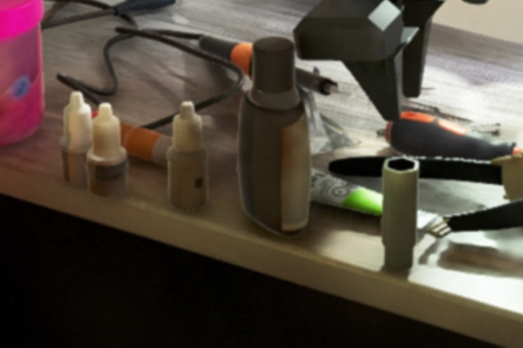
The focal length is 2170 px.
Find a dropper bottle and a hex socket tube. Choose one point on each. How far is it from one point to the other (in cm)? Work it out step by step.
Dropper bottle: at (184, 179), depth ≈ 139.7 cm
Hex socket tube: at (403, 202), depth ≈ 131.8 cm
Difference in the image plane ≈ 14.2 cm
Depth difference = 139.7 - 131.8 = 7.9 cm
Total distance = √(difference in the image plane² + depth difference²) = √(14.2² + 7.9²) = 16.2 cm
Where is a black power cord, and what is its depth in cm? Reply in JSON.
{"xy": [153, 2], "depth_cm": 170.7}
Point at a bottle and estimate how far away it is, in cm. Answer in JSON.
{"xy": [275, 186], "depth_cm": 135.8}
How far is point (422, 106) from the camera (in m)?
1.557
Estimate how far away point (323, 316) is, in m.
1.401
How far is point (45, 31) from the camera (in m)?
1.678
